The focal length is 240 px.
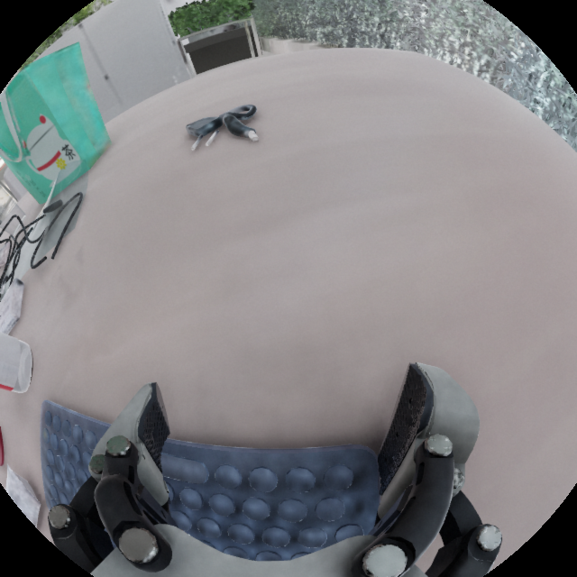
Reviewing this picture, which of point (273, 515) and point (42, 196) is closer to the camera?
point (273, 515)

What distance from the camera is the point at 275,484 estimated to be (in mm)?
85

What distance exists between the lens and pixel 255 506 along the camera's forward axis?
0.080 meters

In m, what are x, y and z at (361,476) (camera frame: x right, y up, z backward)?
(0.033, -0.086, -0.082)

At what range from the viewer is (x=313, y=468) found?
0.288ft

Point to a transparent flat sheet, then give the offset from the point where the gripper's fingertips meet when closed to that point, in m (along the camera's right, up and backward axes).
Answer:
(64,188), offset (-0.358, 0.207, -0.139)

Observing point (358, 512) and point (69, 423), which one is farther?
point (69, 423)

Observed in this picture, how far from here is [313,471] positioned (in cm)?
8.7

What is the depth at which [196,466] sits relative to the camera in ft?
0.300

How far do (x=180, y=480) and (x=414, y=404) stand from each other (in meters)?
0.118

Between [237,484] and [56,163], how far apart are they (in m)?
0.533

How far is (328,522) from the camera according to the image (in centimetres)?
7.3

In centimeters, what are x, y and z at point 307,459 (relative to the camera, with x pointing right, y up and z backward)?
(0.9, -7.8, -9.0)

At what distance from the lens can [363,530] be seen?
6.7cm

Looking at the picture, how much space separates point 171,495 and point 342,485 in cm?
8.9

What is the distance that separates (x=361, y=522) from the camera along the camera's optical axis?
7.0 centimetres

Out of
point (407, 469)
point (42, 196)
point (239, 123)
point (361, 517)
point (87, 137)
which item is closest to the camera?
point (407, 469)
